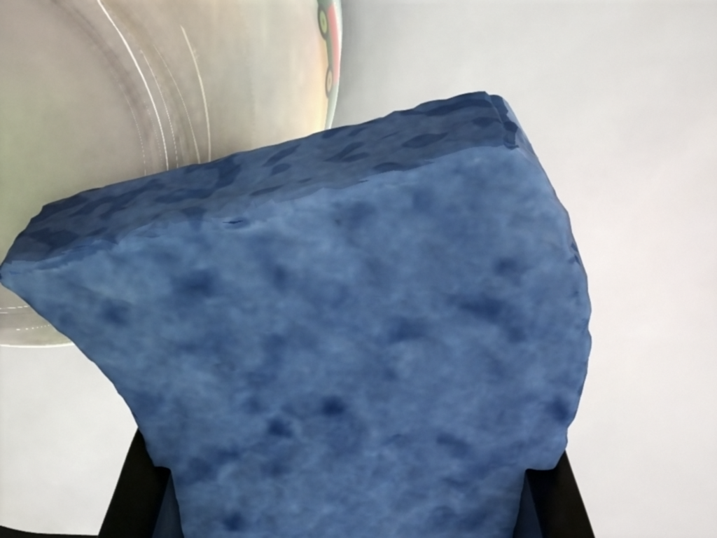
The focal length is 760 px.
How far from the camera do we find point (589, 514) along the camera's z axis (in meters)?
0.293

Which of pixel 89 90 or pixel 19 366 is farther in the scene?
pixel 19 366

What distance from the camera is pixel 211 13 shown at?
121 millimetres

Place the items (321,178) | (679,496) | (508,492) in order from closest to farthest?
(321,178) < (508,492) < (679,496)

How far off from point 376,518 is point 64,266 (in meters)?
0.061

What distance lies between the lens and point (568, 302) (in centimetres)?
9.7

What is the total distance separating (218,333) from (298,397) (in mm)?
15

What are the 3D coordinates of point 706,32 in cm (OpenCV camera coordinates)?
(9.0, -6.1, 19.8)

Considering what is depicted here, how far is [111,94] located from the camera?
4.70 inches

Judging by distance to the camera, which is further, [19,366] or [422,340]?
[19,366]

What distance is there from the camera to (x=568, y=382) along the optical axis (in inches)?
4.07

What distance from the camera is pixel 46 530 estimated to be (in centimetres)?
30.5

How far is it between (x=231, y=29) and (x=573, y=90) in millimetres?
115

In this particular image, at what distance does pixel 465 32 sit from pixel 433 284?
124mm

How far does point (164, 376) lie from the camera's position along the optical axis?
0.103 metres

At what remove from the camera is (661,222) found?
22.7 cm

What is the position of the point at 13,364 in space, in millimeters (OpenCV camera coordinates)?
(-118, 33, 261)

